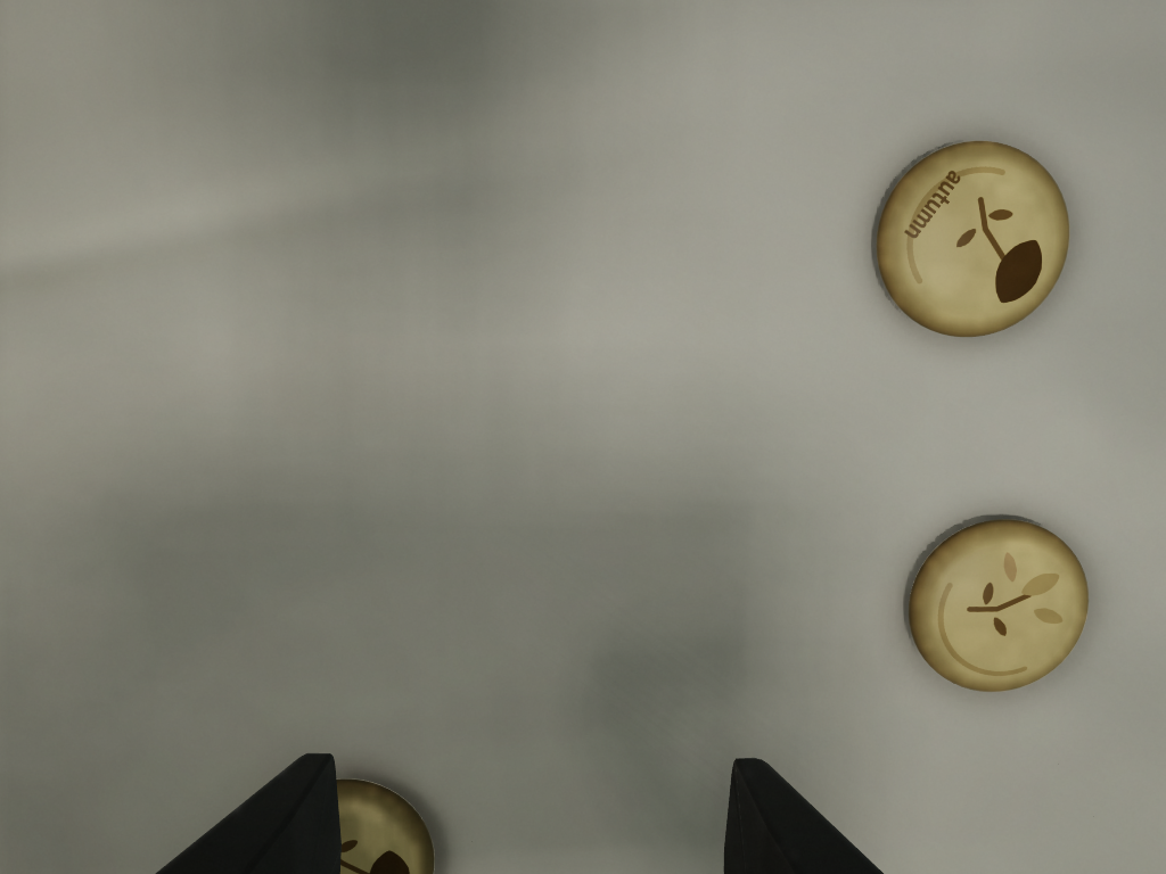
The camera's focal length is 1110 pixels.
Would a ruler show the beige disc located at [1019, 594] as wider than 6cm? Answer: nope
